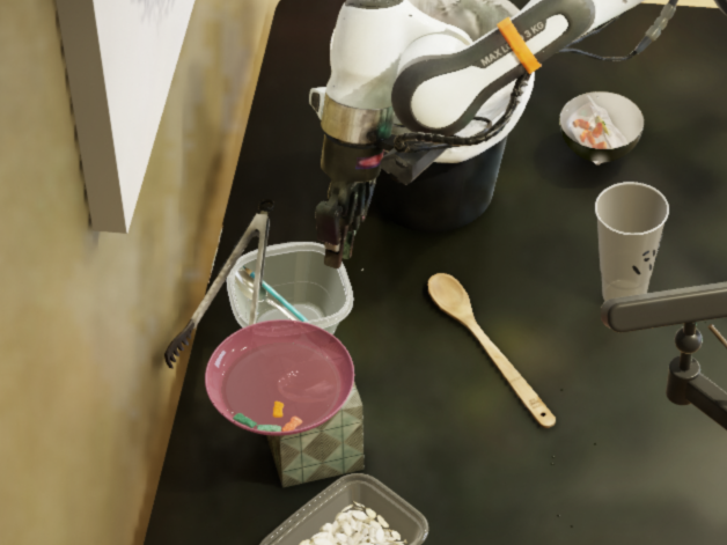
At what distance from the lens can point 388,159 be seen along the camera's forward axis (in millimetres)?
2687

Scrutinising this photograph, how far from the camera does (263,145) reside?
10.819ft

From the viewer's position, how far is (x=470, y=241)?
315.5 centimetres

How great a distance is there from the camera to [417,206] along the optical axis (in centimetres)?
311.9

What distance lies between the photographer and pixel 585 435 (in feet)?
9.554

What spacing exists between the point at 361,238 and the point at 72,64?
3.091 feet

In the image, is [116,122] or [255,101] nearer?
[116,122]

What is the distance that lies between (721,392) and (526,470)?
665 mm

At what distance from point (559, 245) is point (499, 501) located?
1.506ft

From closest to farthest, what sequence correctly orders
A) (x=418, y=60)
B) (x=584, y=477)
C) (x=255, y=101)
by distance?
(x=418, y=60) < (x=584, y=477) < (x=255, y=101)

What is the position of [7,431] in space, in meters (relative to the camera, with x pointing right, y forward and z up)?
(-0.349, 2.190, -0.156)

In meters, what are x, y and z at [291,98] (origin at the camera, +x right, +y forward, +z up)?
(-0.109, 3.365, 0.262)

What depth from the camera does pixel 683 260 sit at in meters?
3.120

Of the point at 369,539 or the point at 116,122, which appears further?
the point at 369,539

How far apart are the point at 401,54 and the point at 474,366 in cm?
50.7

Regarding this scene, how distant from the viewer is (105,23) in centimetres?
227.7

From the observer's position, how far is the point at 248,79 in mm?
3409
